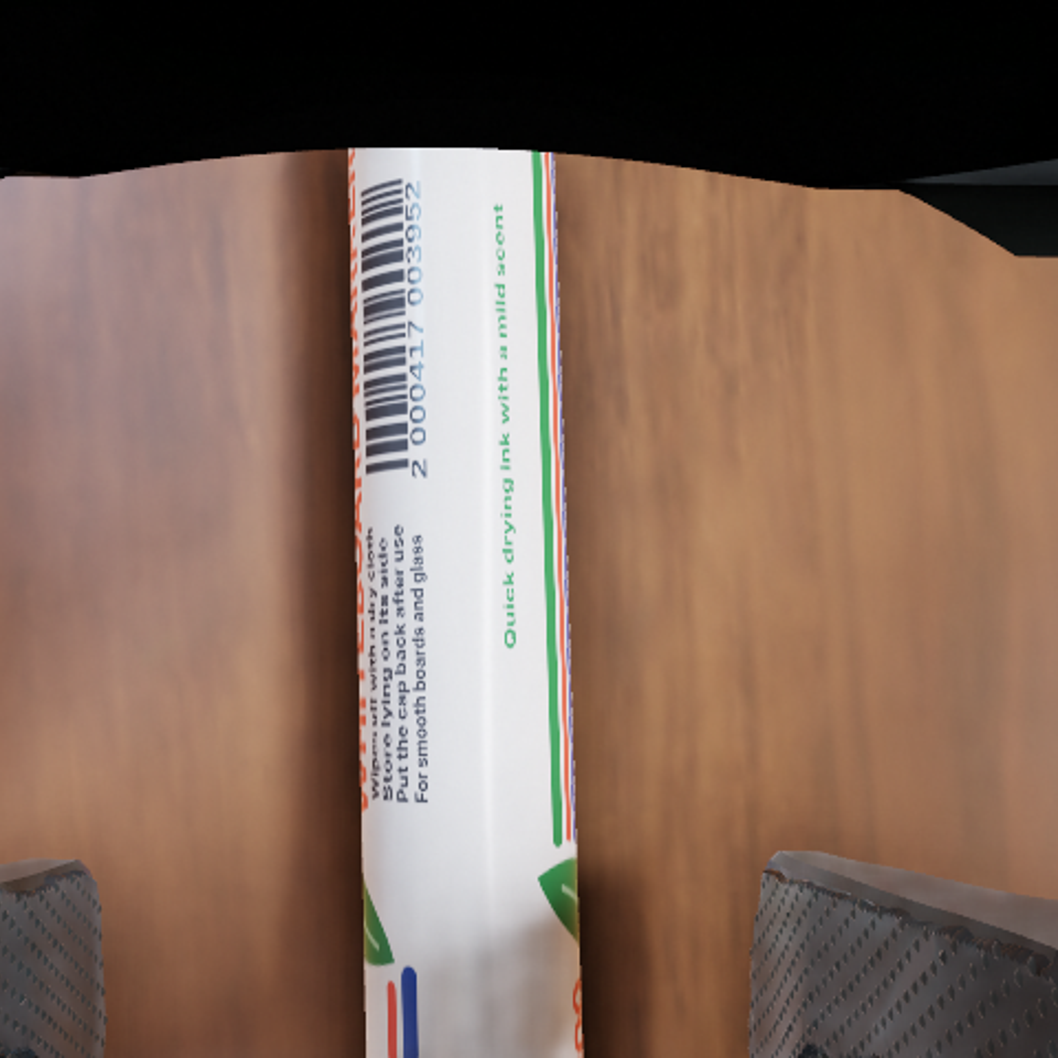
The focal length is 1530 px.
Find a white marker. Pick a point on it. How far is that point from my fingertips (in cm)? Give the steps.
Where the fingertips would meet: at (426, 950), depth ~ 10.3 cm
White marker: at (499, 893), depth ~ 10.5 cm
Forward = object depth - fingertip depth = 10.5 - 10.3 = 0.2 cm
Right of the fingertips ~ 0.5 cm
Down from the fingertips ~ -0.3 cm
Total distance = sqrt(forward**2 + right**2 + down**2) = sqrt(0.2**2 + 0.5**2 + (-0.3)**2) = 0.6 cm
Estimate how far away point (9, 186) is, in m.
0.13
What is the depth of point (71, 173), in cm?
1.7
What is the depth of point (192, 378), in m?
0.13
